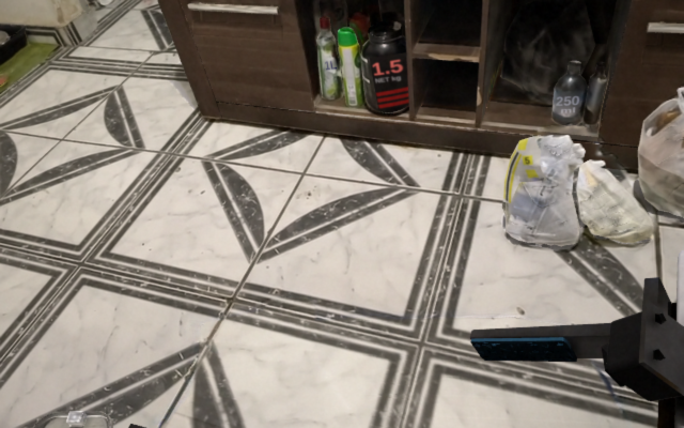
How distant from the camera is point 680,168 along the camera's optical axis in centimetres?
112.4

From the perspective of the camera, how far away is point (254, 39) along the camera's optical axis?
1.474 meters

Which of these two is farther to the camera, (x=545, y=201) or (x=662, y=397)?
(x=545, y=201)

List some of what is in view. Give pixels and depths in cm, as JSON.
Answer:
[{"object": "printed shopping bag", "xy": [542, 218], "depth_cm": 115.9}, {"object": "green spray can", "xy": [350, 61], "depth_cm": 145.0}, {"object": "cream shopping bag", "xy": [620, 215], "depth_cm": 117.2}, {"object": "small clear bottle", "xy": [571, 113], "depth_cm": 133.2}]

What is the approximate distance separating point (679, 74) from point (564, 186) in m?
0.347

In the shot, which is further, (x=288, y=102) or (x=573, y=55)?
(x=288, y=102)

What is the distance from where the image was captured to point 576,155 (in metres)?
1.074

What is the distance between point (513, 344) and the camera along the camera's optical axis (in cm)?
28.5

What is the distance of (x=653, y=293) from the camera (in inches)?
9.65

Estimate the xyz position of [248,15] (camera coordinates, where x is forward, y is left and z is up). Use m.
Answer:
(1.426, 0.248, 0.526)

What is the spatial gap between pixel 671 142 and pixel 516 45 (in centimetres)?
43.3

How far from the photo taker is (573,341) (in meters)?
0.267

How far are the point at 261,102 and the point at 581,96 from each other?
35.20 inches

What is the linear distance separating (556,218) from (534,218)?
44mm

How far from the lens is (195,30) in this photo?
152.7 centimetres

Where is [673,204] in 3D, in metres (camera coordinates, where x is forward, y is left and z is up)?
(1.199, -0.740, 0.020)

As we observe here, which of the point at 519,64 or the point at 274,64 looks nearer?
the point at 519,64

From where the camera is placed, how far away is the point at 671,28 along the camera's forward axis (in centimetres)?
106.1
